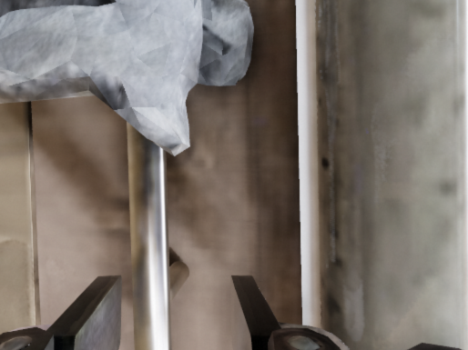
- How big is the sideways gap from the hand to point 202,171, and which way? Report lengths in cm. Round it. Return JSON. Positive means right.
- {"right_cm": 1}
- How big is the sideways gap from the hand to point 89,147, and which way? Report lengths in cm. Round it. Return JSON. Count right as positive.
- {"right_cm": -4}
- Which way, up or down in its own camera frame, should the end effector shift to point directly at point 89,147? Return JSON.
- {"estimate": "up"}
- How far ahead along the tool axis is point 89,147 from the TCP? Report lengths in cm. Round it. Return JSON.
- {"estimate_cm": 3}
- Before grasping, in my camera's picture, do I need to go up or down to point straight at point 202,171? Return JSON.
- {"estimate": "up"}
